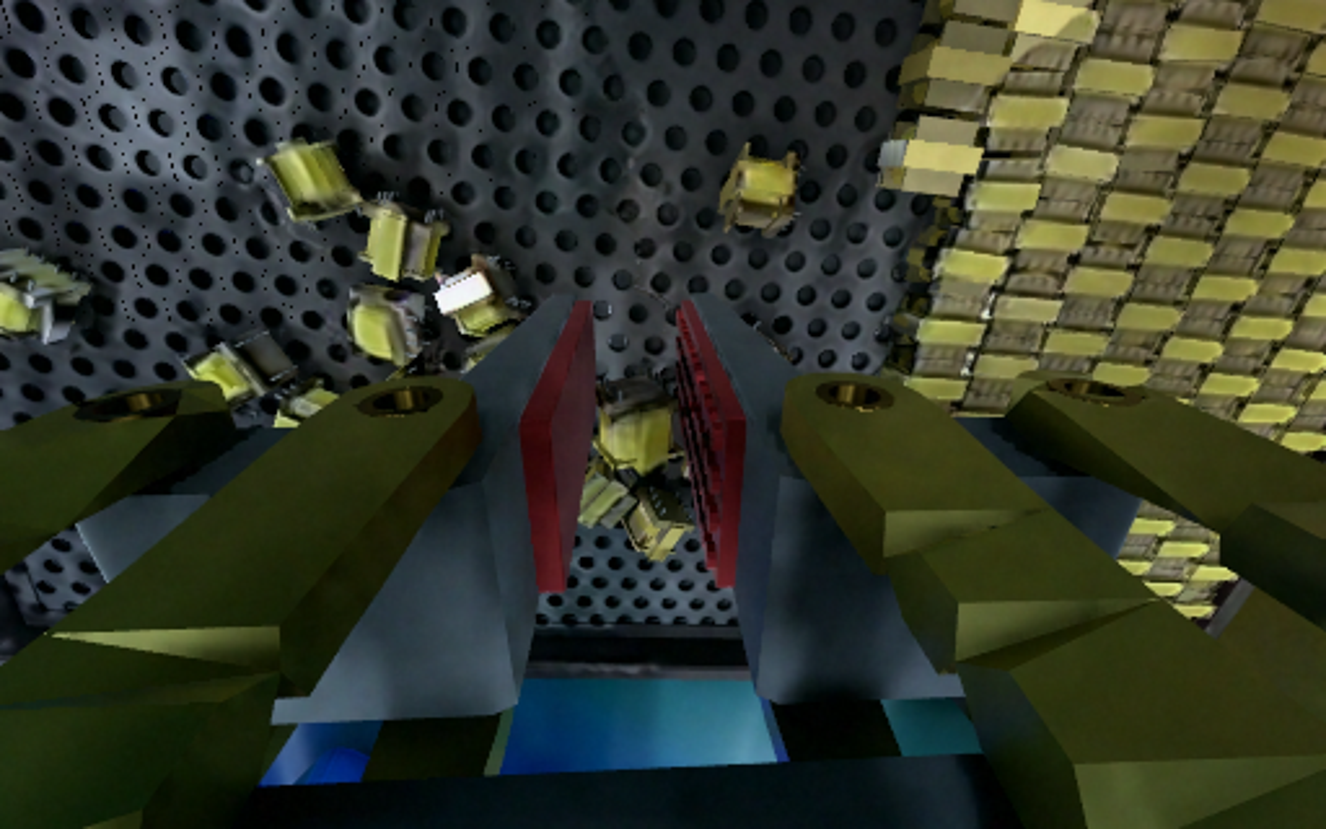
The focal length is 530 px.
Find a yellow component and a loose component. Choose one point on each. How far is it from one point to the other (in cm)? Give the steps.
Yellow component: at (990, 371), depth ≈ 14.1 cm
Loose component: at (234, 361), depth ≈ 12.5 cm
Offset in the image plane ≈ 19.1 cm
Depth offset = 14.1 - 12.5 = 1.6 cm
Distance = sqrt(offset in the image plane^2 + depth offset^2) = sqrt(19.1^2 + 1.6^2) = 19.2 cm
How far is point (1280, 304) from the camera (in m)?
0.14
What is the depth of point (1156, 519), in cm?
16.8
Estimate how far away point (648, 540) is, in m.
0.15
